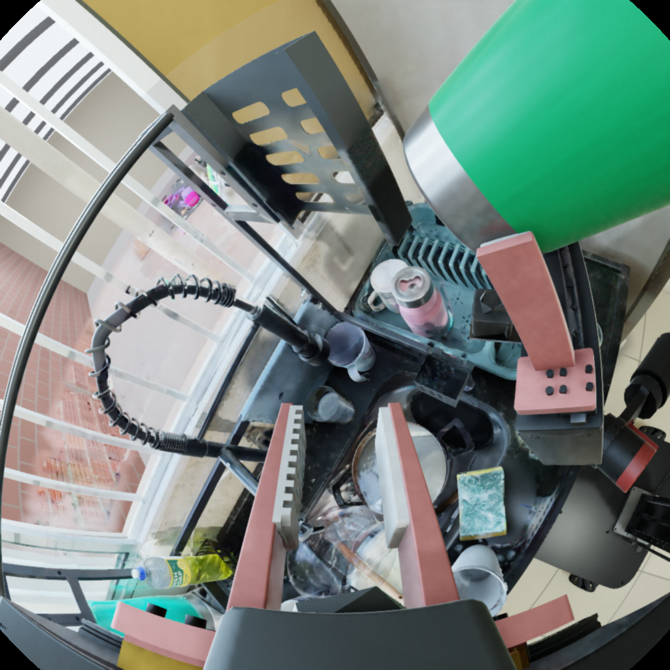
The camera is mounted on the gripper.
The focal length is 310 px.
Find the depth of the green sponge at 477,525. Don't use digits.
Four hundred four millimetres

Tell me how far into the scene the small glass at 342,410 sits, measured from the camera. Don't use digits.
Five hundred fifty-seven millimetres

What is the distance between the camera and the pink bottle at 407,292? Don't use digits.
Four hundred ninety-eight millimetres

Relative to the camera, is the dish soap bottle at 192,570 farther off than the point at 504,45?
Yes

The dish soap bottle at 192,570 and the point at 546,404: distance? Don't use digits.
Five hundred ninety-six millimetres

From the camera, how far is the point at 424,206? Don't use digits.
Six hundred sixty-three millimetres

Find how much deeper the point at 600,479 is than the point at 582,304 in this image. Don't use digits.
Five hundred sixty-three millimetres

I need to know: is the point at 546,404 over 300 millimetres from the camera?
No

